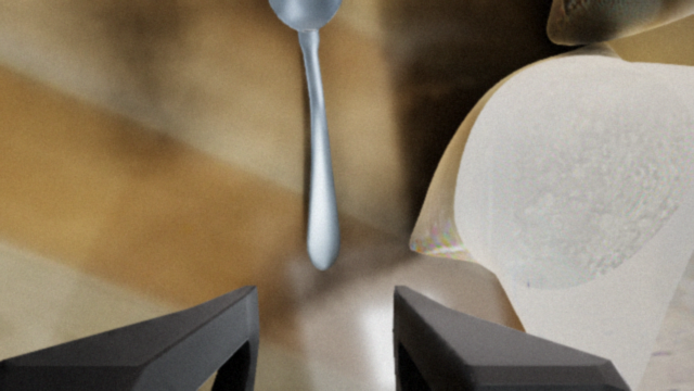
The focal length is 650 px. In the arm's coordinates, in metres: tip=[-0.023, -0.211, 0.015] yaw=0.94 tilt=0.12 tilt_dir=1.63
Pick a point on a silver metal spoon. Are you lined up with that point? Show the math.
Silver metal spoon: pixel (324, 247)
Spot straight below the gripper: (309, 199)
Offset right in the image ~ 0.005 m
Offset up in the image ~ -0.021 m
Image right, in the arm's axes = (cos(yaw), sin(yaw)) = (cos(0.94), sin(0.94)) = (0.590, 0.808)
Image up, in the arm's axes = (-sin(yaw), cos(yaw)) = (-0.808, 0.590)
Move = offset right * image right + offset up * image up = 0.005 * (0.590, 0.808) + (-0.021) * (-0.808, 0.590) = (0.020, -0.008) m
Goal = tip + move = (-0.023, -0.211) + (0.020, -0.008) = (-0.003, -0.219) m
Length of the move = sqrt(0.020**2 + (-0.008)**2) = 0.022 m
Lined up (within 0.02 m)? 0.022 >= 0.02, so no
